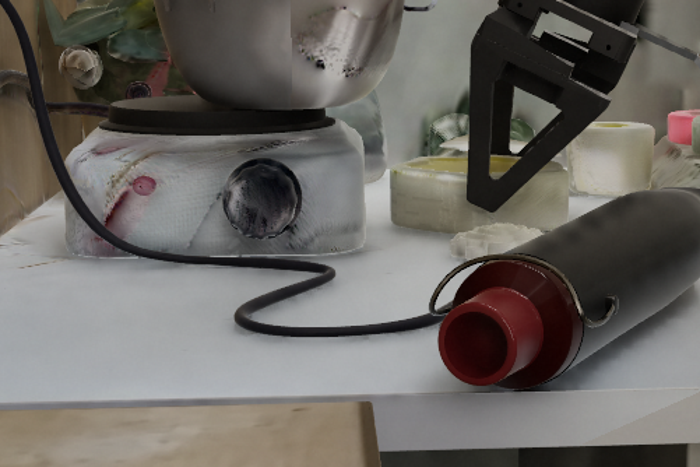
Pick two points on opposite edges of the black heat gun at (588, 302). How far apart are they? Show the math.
Actual span ≈ 4.2 cm
Opposite edges: (557, 227), (606, 343)
Apparent span = √((606 − 557)² + (343 − 227)²) = 126 px
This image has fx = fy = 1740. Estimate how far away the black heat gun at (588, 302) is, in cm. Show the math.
Depth = focal length × actual span / apparent span = 1740 × 4.2 / 126 = 58.0 cm
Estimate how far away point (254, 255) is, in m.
0.767
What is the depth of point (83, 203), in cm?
73.1
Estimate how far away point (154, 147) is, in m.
0.760
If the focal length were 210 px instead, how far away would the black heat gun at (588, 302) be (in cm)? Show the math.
Depth = focal length × actual span / apparent span = 210 × 4.2 / 126 = 7.0 cm
